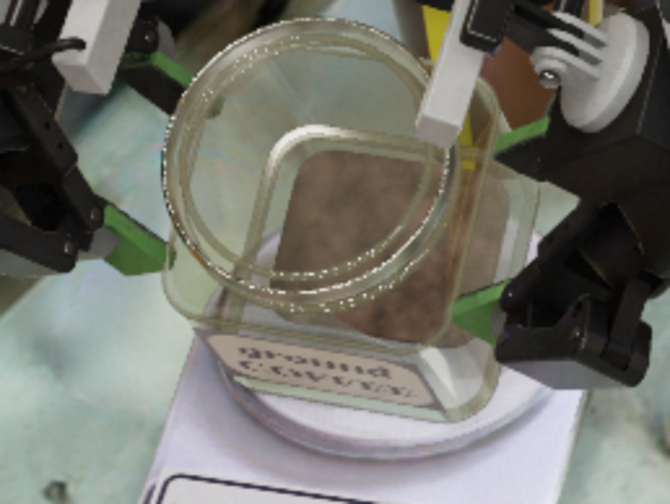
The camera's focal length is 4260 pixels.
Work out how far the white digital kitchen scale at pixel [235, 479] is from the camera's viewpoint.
about 157 centimeters
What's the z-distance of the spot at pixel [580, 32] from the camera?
about 135 centimeters
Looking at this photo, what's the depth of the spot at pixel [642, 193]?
about 137 centimeters
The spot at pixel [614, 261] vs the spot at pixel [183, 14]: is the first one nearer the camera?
yes
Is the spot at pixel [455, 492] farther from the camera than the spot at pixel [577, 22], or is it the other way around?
the spot at pixel [455, 492]
